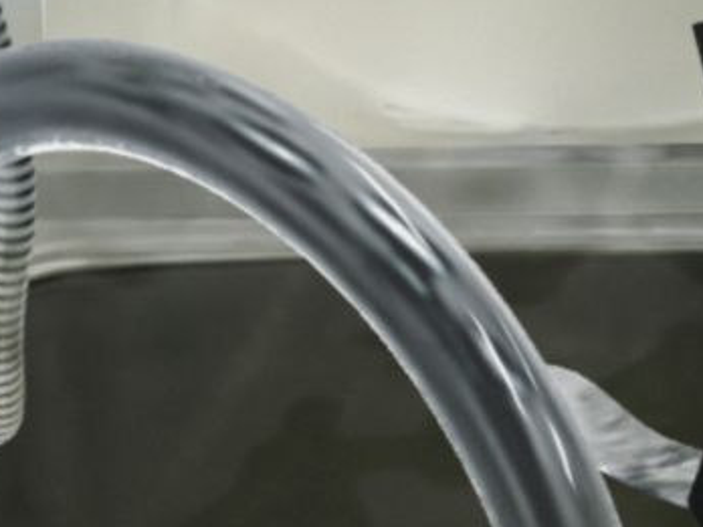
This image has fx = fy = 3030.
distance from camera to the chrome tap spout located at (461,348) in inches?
18.2 inches

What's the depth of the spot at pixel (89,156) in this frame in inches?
45.3 inches

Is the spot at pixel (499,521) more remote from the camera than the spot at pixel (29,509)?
No

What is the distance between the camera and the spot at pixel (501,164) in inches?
45.3 inches

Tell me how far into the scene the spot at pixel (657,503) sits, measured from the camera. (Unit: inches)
46.0 inches

